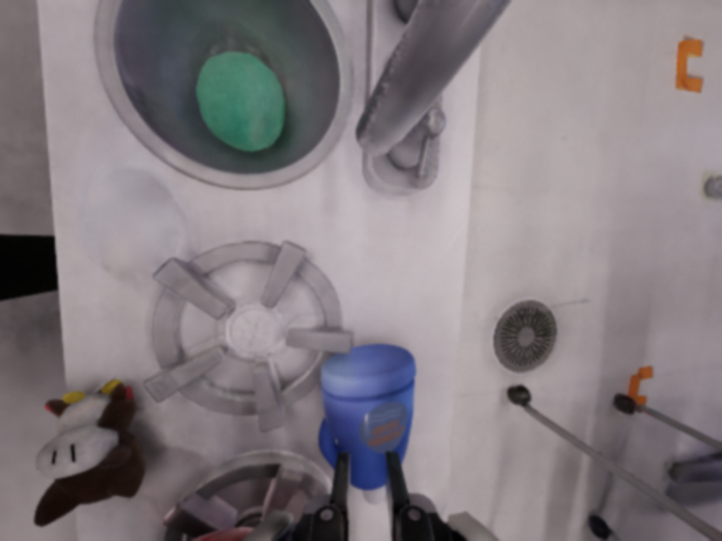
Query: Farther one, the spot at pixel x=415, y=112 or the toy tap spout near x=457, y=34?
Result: The spot at pixel x=415, y=112
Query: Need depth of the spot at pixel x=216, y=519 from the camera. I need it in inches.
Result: 8 in
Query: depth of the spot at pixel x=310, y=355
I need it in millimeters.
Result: 209 mm
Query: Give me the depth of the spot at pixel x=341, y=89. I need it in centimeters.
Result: 20 cm
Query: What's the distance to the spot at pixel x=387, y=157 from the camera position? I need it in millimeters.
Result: 191 mm
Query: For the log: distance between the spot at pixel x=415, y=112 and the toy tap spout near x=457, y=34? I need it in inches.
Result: 1 in
